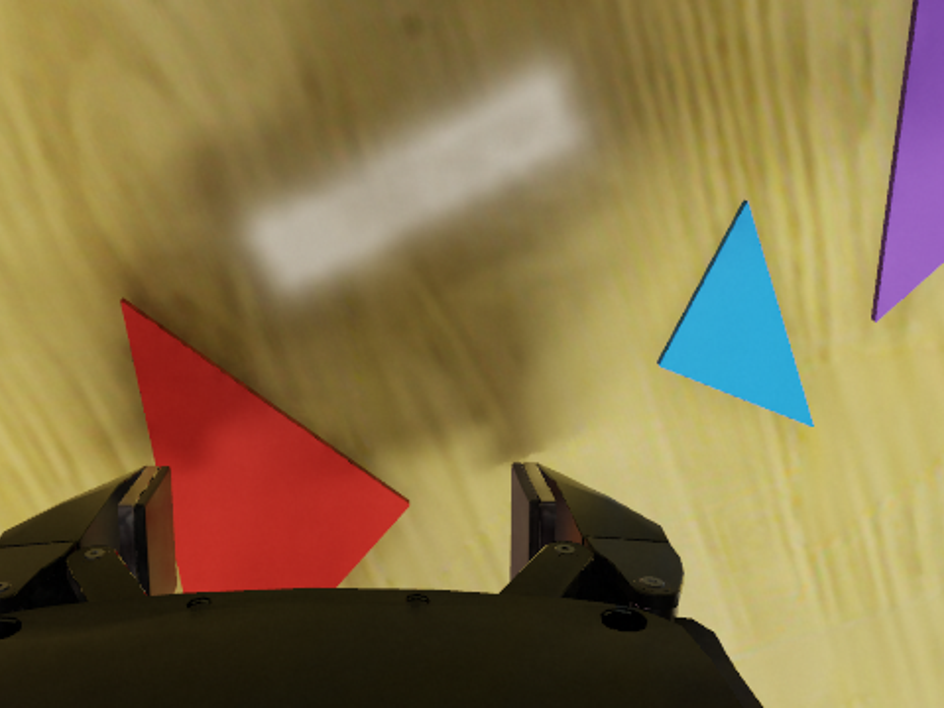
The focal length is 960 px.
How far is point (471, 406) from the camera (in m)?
0.233
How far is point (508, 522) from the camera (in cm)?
24.3
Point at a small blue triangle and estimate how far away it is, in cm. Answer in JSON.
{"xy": [732, 303], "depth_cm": 22.2}
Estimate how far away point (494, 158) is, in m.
0.213
